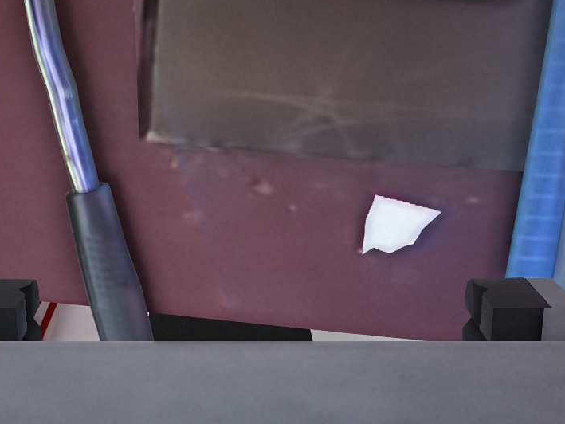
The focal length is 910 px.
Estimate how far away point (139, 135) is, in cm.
40.3
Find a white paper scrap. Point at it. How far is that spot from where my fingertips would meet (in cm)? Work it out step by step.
Where the fingertips would meet: pixel (251, 313), depth ~ 16.9 cm
White paper scrap: pixel (396, 219), depth ~ 41.4 cm
Forward = object depth - fingertip depth = 41.4 - 16.9 = 24.5 cm
Right of the fingertips ~ 7.1 cm
Down from the fingertips ~ -1.1 cm
Distance = sqrt(forward**2 + right**2 + down**2) = sqrt(24.5**2 + 7.1**2 + (-1.1)**2) = 25.5 cm
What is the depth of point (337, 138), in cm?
40.5
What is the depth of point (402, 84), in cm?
39.9
